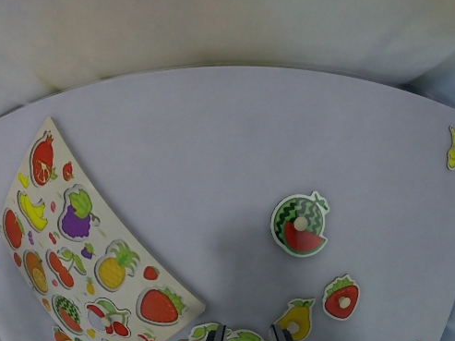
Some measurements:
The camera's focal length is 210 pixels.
Counting only the direction the gripper points, the wooden fruit puzzle board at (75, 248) is ahead of the jaw tips by 2.9 cm.
To reach the wooden fruit puzzle board, the hand has to go left.
The left-right offset of the surface at (258, 296) with respect to the end effector is 1.1 cm right.
Measured left/right from the fingertips, the surface at (326, 94) sits 8.3 cm right.
To point right at the surface at (201, 289), I need to shift 4.6 cm left and 2.6 cm up.
In the gripper's forward direction, the gap from the tips to the surface at (258, 296) measures 4.8 cm.
